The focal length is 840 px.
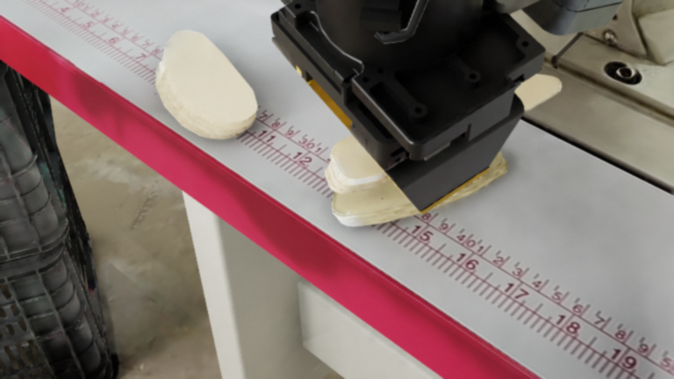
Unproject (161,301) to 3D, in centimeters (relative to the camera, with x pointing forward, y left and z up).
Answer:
(135.4, 28.2, -17.9)

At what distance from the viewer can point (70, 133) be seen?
1652 millimetres

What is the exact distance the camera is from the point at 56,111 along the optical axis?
1702 mm

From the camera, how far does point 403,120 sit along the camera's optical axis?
274 mm

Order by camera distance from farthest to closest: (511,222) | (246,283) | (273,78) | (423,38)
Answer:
(246,283) → (273,78) → (511,222) → (423,38)

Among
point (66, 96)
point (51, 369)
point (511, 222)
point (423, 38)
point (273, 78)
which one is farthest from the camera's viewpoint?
point (51, 369)

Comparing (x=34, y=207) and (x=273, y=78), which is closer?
(x=273, y=78)

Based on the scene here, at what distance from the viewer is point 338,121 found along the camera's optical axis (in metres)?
0.44

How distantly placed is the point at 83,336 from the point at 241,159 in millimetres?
834

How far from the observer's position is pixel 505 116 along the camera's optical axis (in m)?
0.29

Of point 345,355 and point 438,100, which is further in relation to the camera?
point 345,355

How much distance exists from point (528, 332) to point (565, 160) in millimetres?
108

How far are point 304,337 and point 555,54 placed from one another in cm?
65.7

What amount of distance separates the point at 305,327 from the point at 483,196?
650 millimetres

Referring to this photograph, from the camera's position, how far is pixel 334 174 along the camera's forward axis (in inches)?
14.60

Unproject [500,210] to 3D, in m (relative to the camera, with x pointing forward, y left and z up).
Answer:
(0.393, -0.076, -0.010)

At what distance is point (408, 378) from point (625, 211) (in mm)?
552

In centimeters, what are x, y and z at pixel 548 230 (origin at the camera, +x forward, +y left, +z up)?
(38.3, -9.6, -1.9)

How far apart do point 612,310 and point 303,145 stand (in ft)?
0.56

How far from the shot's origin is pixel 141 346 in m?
1.29

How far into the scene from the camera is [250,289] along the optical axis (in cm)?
89.8

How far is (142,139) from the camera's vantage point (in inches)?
18.35

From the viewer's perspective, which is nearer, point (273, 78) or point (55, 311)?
point (273, 78)
